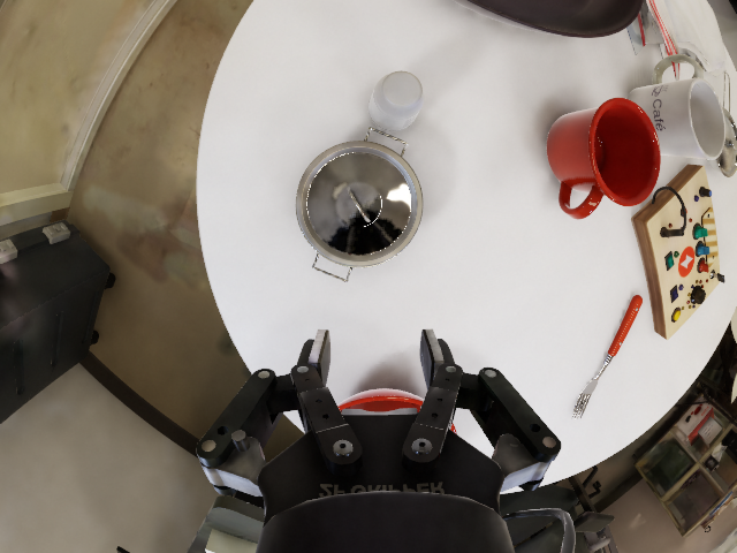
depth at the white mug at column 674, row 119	18 cm.
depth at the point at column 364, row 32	23 cm.
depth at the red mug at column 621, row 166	24 cm.
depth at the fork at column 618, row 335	32 cm.
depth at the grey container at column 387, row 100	19 cm.
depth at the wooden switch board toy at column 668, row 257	27 cm.
